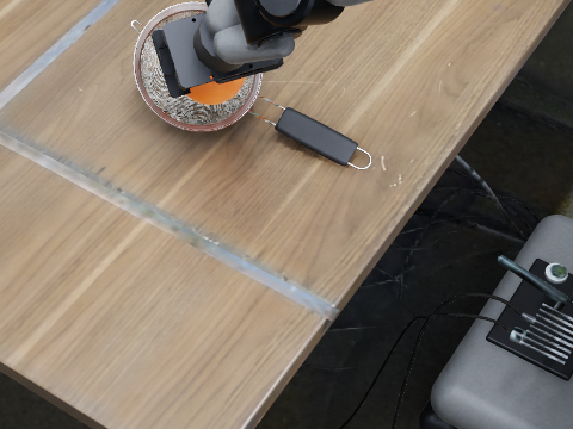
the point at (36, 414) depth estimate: 2.00 m
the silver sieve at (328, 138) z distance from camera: 1.20 m
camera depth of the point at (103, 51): 1.32 m
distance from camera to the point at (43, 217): 1.16 m
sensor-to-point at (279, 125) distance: 1.21 m
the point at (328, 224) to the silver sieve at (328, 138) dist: 0.11 m
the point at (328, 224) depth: 1.15 m
